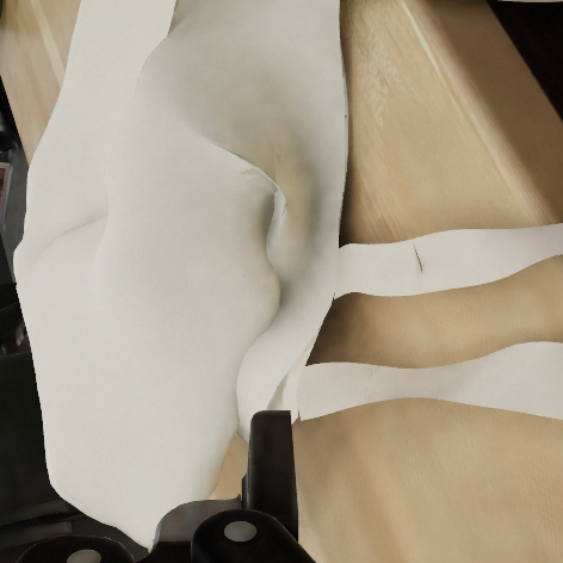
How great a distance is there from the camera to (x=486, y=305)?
365mm

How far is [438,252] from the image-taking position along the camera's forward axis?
0.359 metres

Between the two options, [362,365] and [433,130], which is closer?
[433,130]

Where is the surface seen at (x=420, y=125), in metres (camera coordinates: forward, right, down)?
(0.384, 0.056, -0.063)

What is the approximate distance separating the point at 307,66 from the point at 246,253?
0.292 feet

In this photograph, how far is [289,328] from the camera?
43.9 cm

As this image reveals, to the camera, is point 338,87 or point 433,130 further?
point 338,87

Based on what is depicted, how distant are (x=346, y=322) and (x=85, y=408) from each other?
0.160 m

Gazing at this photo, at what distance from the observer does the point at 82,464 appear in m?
0.531

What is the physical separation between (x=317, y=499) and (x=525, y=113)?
0.253 metres

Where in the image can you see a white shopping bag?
(212, 113)

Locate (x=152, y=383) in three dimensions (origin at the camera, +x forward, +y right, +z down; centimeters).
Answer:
(47.9, -6.6, 5.2)

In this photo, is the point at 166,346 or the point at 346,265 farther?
the point at 166,346

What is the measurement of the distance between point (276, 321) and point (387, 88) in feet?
0.390

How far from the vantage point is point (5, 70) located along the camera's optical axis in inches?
40.98

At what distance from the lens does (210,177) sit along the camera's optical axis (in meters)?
0.413

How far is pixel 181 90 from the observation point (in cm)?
41.9

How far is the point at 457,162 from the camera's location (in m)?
0.367
